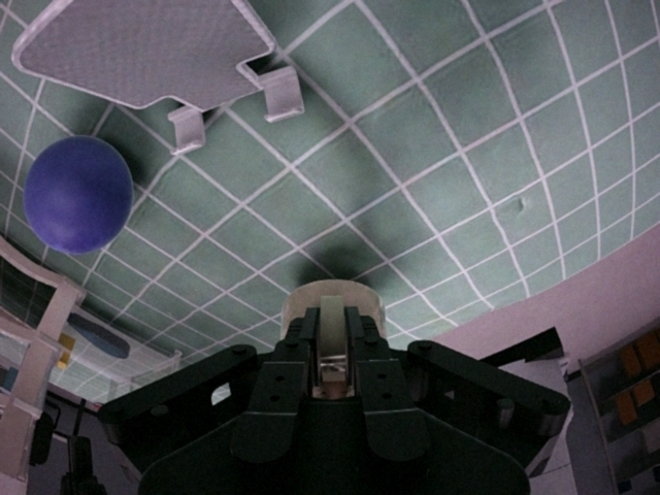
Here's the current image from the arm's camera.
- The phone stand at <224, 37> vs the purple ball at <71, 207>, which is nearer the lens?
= phone stand
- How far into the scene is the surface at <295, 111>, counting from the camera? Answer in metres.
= 0.125
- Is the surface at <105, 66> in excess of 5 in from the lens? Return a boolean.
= False
